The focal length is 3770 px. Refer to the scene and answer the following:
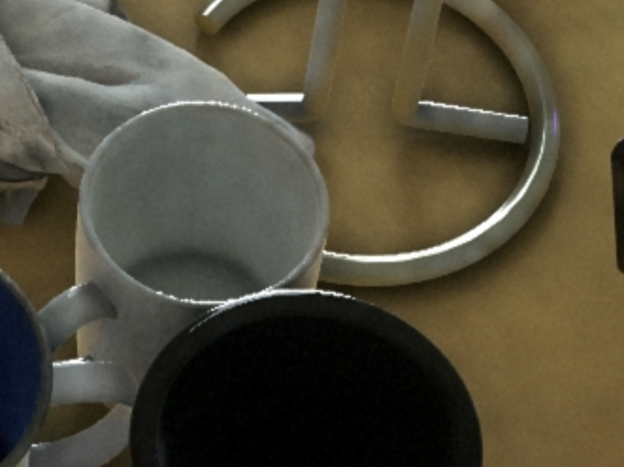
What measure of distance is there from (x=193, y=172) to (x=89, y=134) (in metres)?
0.044

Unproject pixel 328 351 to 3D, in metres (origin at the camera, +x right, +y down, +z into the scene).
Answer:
(0.005, 0.035, 1.134)

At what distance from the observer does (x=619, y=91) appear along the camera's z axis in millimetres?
1291

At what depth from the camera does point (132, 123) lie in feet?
3.816

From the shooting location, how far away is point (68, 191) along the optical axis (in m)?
1.247

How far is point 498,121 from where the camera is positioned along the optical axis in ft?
4.151

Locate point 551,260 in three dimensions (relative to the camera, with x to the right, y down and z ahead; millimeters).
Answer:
(80, 9, 1250)

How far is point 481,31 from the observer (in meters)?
1.300

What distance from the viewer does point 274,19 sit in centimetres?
129.4

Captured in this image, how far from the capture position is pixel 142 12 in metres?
1.290

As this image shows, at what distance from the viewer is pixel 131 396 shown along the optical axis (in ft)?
3.733
